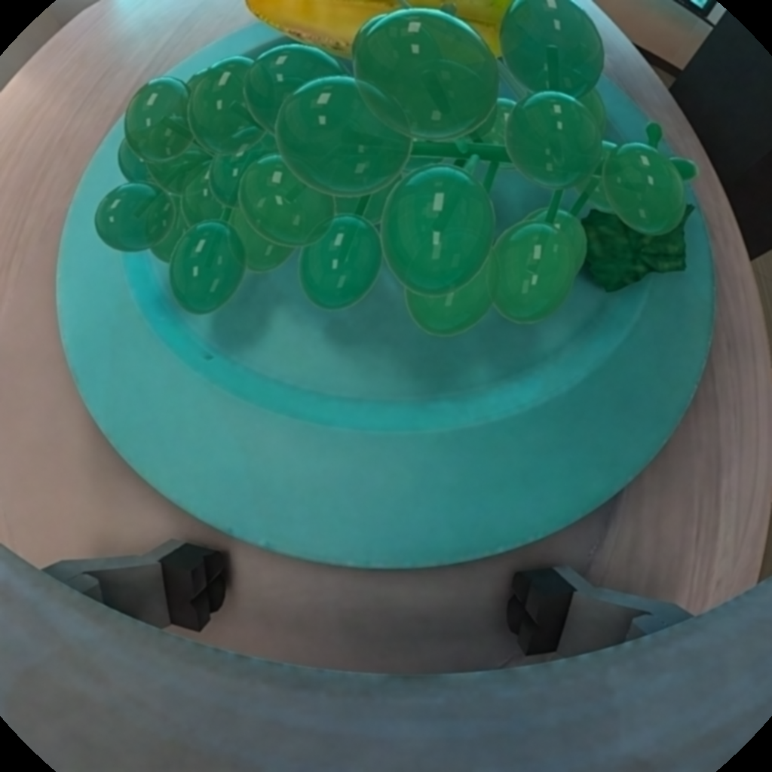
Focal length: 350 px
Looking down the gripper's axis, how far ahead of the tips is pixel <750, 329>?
0.9 cm
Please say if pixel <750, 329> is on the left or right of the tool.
right
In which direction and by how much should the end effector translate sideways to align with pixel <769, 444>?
right 17.7 cm
